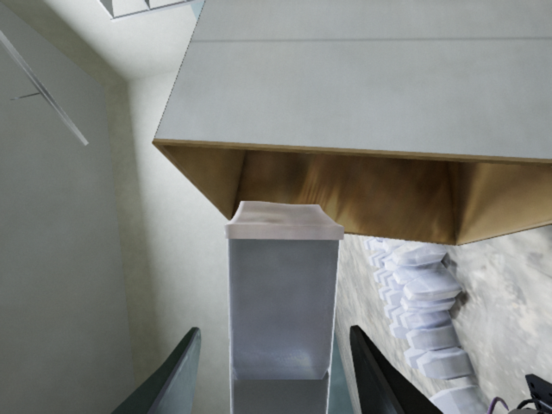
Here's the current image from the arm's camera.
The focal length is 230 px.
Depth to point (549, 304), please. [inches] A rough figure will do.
15
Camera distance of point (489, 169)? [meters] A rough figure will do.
0.32
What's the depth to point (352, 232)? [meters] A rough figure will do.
0.40
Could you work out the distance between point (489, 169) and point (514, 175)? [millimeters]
44
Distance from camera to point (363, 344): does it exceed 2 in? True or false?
true
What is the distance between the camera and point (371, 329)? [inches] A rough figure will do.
56
